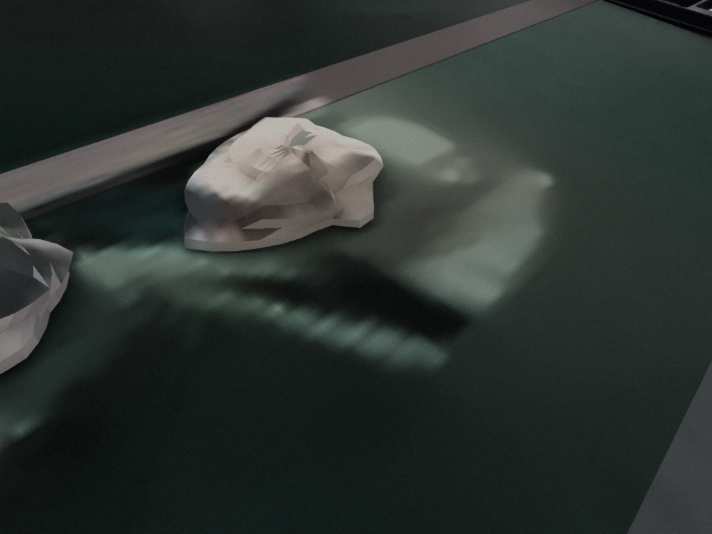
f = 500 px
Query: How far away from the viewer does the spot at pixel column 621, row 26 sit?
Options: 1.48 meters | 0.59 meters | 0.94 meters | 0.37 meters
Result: 0.59 meters
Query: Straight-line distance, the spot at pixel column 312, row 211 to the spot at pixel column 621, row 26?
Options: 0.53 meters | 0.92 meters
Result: 0.53 meters
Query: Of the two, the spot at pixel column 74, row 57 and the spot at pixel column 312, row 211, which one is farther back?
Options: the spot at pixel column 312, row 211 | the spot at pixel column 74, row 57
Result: the spot at pixel column 74, row 57
